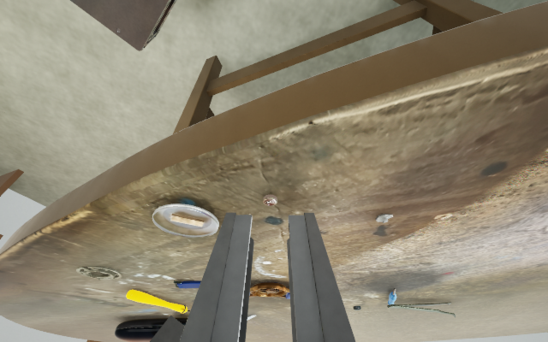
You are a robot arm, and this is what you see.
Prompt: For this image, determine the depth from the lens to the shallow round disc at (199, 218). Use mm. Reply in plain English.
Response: Close to 127 millimetres.

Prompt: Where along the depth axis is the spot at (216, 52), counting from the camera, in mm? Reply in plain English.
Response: Approximately 1021 millimetres.

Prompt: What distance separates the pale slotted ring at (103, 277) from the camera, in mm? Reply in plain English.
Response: Roughly 208 millimetres.

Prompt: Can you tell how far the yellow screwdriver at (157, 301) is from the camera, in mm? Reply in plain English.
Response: About 266 millimetres.

